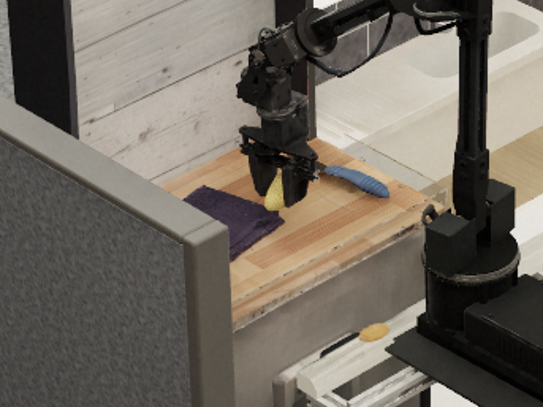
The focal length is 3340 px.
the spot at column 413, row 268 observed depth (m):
3.56
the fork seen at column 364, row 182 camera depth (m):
3.54
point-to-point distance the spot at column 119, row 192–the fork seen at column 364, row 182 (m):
0.48
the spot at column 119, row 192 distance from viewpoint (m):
3.12
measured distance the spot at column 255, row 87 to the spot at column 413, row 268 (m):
0.34
